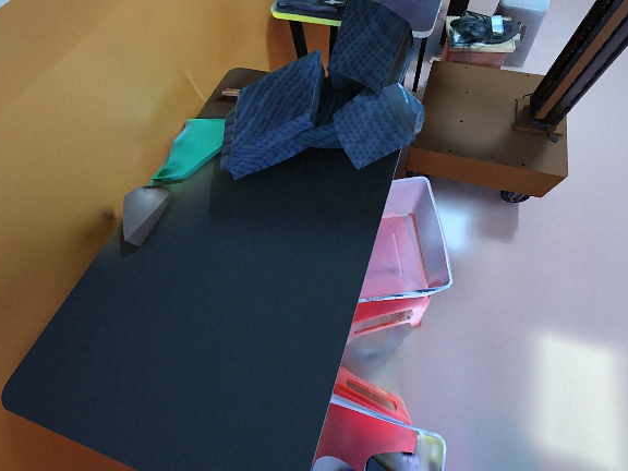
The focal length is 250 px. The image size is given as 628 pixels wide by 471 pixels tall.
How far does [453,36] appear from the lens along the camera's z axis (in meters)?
1.158

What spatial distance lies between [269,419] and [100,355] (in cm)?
29.6

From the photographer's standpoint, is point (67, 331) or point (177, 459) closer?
point (177, 459)

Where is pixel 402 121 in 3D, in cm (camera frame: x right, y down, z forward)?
(15.9, -19.9, 42.1)

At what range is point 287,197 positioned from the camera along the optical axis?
1.705 feet

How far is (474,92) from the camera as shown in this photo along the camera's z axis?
1075 millimetres

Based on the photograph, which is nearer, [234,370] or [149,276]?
[234,370]

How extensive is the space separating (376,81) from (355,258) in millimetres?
308

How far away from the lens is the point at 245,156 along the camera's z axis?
1.580ft

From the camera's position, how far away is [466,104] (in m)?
1.057

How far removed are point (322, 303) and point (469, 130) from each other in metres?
1.043

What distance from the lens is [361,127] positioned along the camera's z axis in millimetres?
422

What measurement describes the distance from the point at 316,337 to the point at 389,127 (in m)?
0.369

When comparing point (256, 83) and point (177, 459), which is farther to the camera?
point (256, 83)

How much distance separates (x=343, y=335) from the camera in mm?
399

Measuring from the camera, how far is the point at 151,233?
543 mm

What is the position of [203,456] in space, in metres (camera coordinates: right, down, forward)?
(-0.146, 0.304, 0.378)
